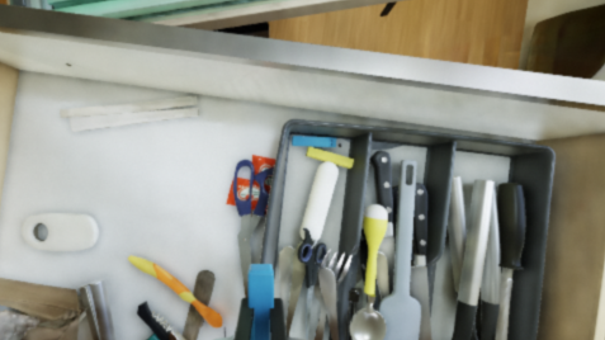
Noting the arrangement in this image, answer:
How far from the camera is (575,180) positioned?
0.377 meters

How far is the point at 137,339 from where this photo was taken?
36.9 centimetres

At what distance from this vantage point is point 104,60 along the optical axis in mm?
272

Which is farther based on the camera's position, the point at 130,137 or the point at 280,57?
the point at 130,137

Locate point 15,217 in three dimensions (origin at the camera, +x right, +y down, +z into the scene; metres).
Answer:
(-0.428, 0.071, 0.347)

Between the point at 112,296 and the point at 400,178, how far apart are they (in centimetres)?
44.2

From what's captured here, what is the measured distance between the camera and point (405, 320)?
0.382m

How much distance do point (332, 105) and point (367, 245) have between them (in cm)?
18.9

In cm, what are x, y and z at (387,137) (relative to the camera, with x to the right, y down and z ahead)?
(10.7, -4.3, 38.3)

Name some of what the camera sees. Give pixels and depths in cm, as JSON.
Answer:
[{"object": "orange utensil", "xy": [160, 275], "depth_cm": 36.1}, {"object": "brown handled knife", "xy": [206, 293], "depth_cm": 37.8}, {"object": "silver metal utensil", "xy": [100, 300], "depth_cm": 33.3}]

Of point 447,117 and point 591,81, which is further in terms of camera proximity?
point 447,117

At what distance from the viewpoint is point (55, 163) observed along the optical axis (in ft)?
1.159

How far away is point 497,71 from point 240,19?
29.4 cm

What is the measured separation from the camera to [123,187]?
1.200ft

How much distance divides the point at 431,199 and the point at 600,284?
17.1 cm

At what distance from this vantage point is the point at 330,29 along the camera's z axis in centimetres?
111.8

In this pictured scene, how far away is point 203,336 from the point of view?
381 millimetres

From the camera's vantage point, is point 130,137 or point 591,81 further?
point 130,137
